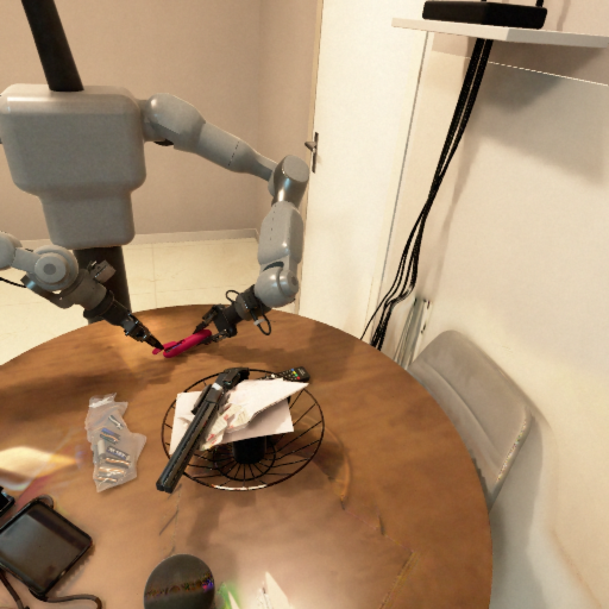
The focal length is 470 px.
Prompt: Would you say the black shallow rectangular tray at <39, 537> sits under 0.6 m away from the camera?
Response: No

Prompt: Do you think point <86, 232> or the looped cable at <48, 598> is closer to the camera?
Response: The looped cable at <48, 598>

Prompt: depth of the crumpled paper packet at <212, 440>
Response: 0.848 m

